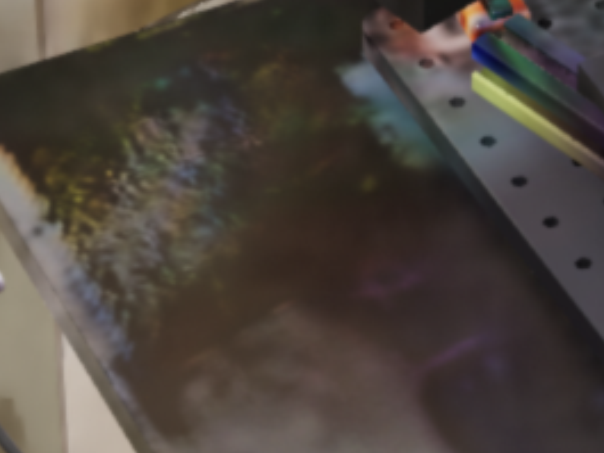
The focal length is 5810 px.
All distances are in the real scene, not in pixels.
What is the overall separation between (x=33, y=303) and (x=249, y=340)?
347mm

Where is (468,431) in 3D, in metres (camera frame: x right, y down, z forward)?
(0.060, 0.074, 2.105)

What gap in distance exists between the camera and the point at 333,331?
214.5 cm

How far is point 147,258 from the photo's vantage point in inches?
85.69

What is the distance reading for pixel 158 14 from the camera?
7.948 ft

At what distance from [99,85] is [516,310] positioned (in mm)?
205

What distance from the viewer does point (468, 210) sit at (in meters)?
2.192

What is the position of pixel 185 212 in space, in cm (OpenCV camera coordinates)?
(-4.4, -0.5, 219.5)

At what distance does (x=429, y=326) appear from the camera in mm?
2146

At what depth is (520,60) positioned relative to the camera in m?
2.197

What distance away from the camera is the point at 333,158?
2216 millimetres

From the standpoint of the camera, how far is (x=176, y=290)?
2.163 meters

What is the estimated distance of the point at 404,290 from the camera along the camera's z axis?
2.161 meters

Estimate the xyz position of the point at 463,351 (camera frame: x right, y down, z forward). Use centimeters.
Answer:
(6.0, 4.6, 213.6)
